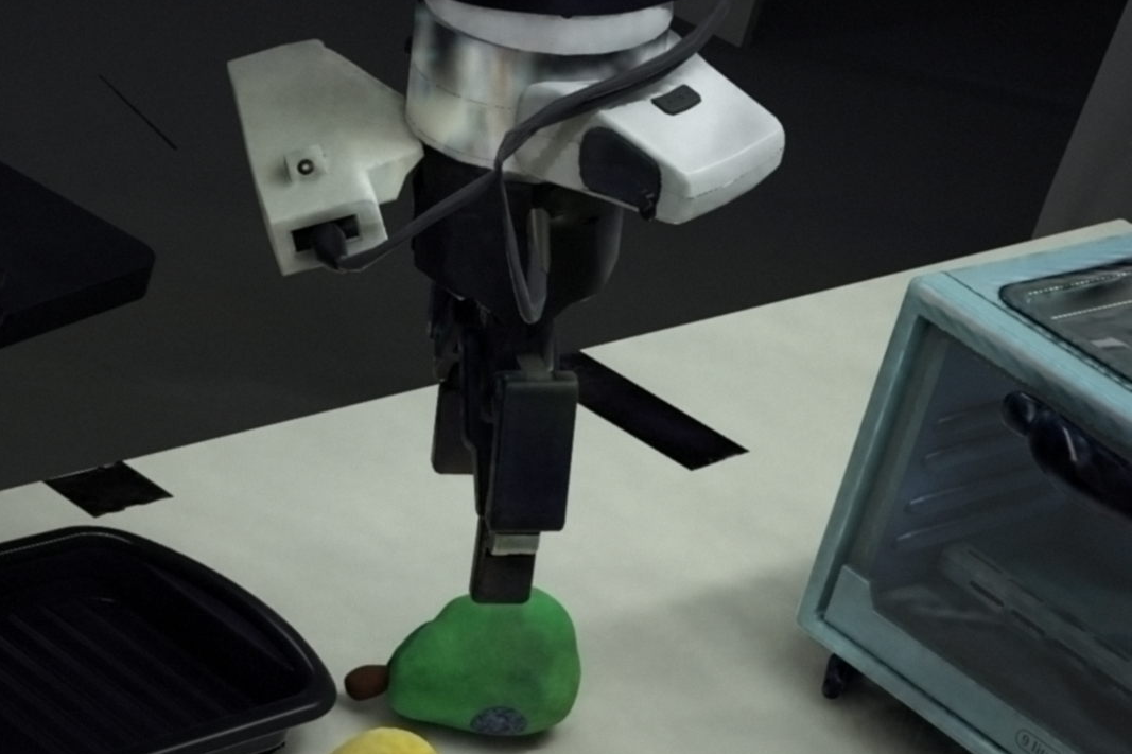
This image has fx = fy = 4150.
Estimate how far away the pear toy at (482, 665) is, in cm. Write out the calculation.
Real size ≈ 9.7 cm
Opposite edges: (343, 681), (579, 654)
Size in pixels = √((579 - 343)² + (681 - 654)²) = 238 px
Depth = focal length × real size / size in pixels = 4150 × 9.7 / 238 = 169.1 cm
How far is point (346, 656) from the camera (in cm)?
175.2
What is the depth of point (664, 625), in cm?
185.4
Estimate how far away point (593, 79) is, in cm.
140.8
